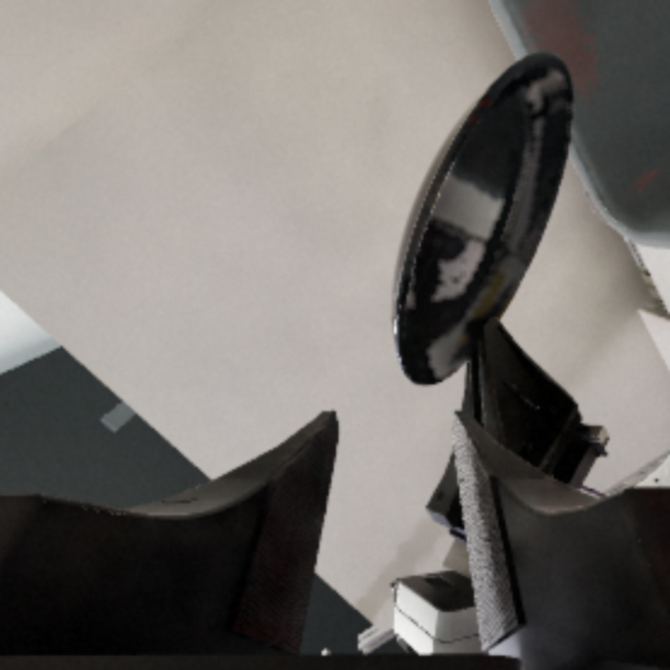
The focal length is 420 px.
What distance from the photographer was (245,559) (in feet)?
0.263

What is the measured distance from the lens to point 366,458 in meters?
0.794

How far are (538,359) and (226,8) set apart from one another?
715 mm

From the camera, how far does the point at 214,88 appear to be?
637 mm

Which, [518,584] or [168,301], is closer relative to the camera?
[518,584]

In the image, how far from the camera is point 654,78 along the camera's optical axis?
0.266 m

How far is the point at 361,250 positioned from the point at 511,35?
414 mm

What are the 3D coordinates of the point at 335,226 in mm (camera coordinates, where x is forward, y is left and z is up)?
(675, -16, 170)

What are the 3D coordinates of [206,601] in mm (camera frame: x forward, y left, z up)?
(68, 18, -41)

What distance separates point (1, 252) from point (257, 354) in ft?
1.277

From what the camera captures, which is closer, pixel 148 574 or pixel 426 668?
pixel 426 668

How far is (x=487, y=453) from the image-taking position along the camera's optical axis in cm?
9.4

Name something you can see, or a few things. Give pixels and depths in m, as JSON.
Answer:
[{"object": "black plate", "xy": [455, 247], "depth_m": 0.188}]

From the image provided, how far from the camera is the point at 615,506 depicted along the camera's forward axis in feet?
0.108

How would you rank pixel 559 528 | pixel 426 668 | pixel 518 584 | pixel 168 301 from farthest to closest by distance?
pixel 168 301
pixel 518 584
pixel 559 528
pixel 426 668

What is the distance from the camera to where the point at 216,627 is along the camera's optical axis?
0.071 m

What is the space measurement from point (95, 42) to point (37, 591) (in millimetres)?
659

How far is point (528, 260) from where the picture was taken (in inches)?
9.57
